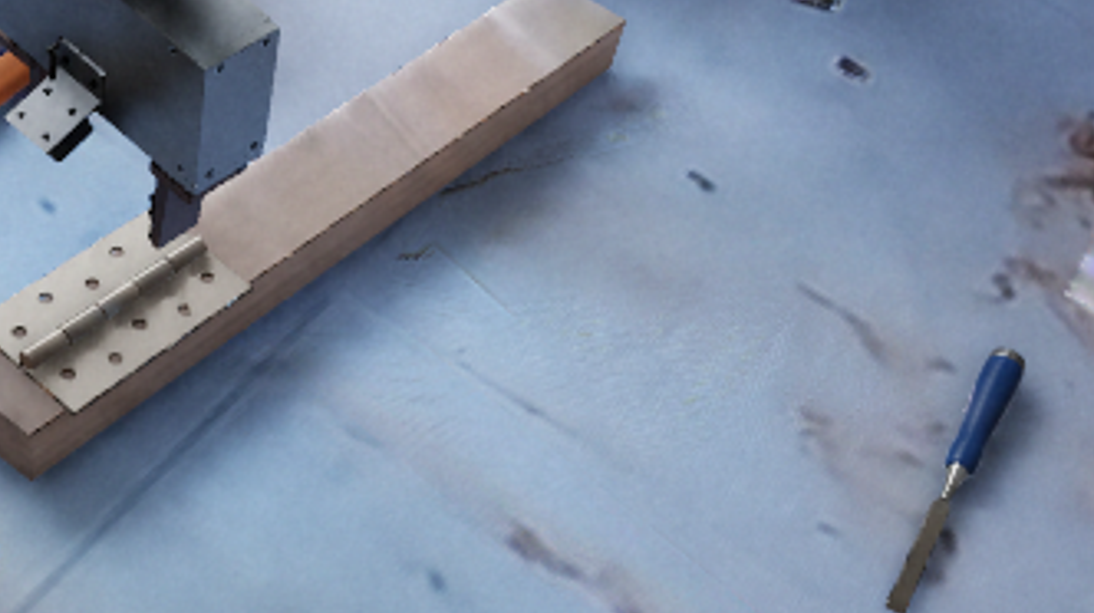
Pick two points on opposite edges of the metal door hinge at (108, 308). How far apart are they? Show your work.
Actual size ≈ 12.2 cm
Edges: (26, 367), (203, 241)
Size in pixels = √((203 − 26)² + (367 − 241)²) = 217 px
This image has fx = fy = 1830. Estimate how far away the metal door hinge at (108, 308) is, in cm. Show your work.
Distance from the camera = focal length × actual size / size in pixels = 1830 × 12.2 / 217 = 102.9 cm
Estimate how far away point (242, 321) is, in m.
1.051
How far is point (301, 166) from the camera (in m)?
1.083
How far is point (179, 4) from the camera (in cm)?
78.8
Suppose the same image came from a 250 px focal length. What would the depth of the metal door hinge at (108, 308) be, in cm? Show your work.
Distance from the camera = focal length × actual size / size in pixels = 250 × 12.2 / 217 = 14.1 cm
